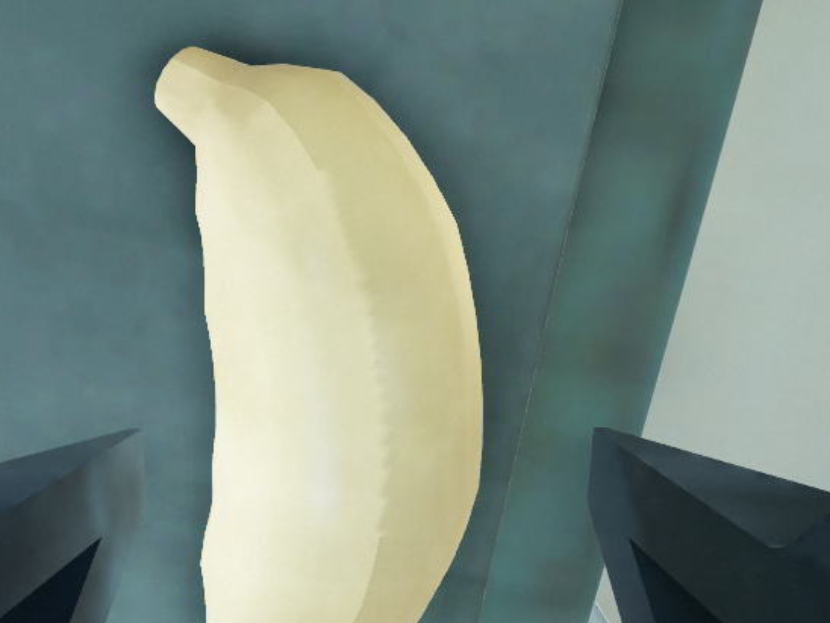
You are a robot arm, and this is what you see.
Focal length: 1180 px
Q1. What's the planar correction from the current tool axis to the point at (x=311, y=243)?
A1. You'd move 0.3 inches left and 1.2 inches up.

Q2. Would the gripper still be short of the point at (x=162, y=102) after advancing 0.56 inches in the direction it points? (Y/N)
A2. Y

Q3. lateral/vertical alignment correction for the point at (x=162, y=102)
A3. Roughly 1.1 inches left and 1.7 inches up.

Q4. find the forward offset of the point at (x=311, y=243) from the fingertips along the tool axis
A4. Around 0.2 inches forward.

